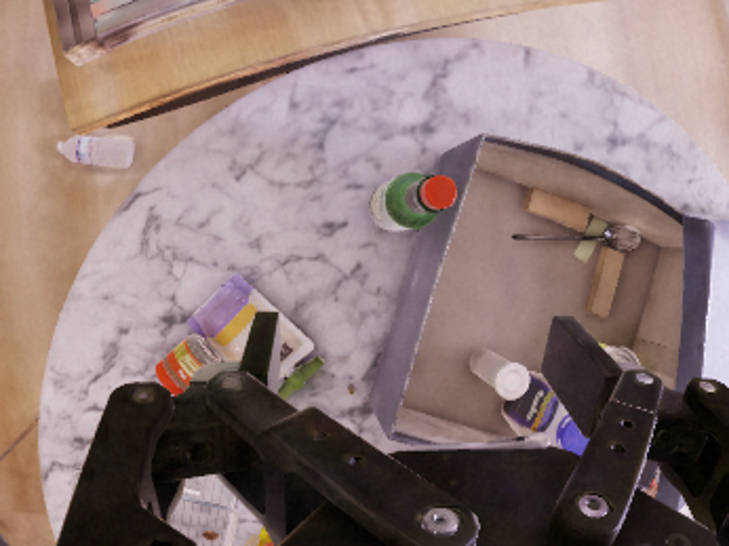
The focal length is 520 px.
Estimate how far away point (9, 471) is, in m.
1.28
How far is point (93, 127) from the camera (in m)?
0.47
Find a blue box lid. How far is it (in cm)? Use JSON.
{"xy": [711, 315], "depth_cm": 40.8}
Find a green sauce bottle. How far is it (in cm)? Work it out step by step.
Pixel: (405, 209)
Edges: (406, 172), (406, 229)
Apparent size = 229 − 172 = 57 px
True size ≈ 4.7 cm
Depth = focal length × true size ÷ apparent size = 520 × 4.7 ÷ 57 = 42.9 cm
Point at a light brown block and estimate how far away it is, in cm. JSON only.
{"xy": [542, 205], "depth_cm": 51.3}
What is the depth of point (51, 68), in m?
1.19
